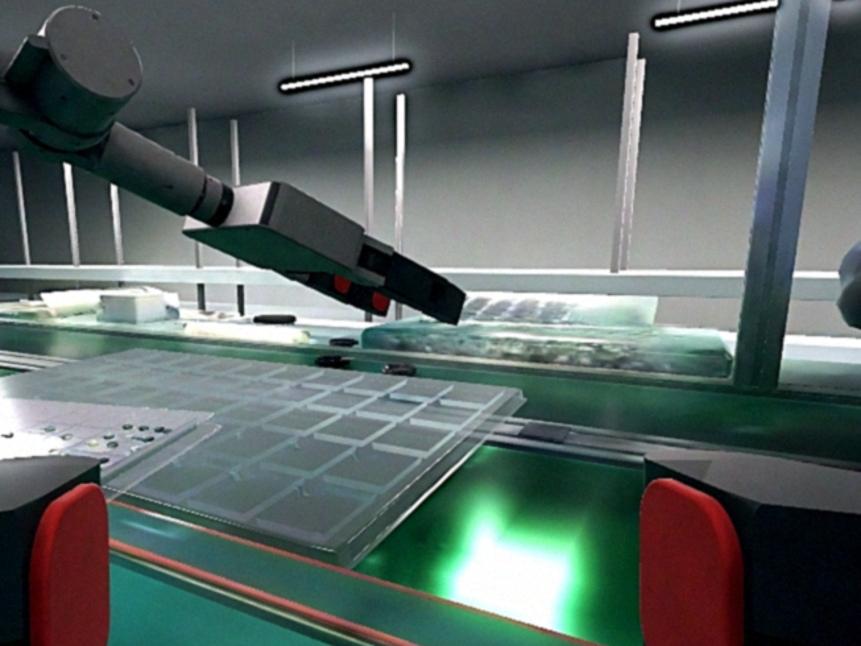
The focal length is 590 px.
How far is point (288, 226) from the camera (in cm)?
52.0
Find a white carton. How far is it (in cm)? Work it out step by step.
Position in the image: (108, 310)
Edge pixels: (50, 309), (177, 303)
Size in pixels = √((177 - 50)² + (309 - 303)²) = 127 px
Physical size ≈ 27.0 cm
Depth = focal length · physical size / size in pixels = 590 · 27.0 / 127 = 125.4 cm
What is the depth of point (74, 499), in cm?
9.3
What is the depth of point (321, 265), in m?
0.591
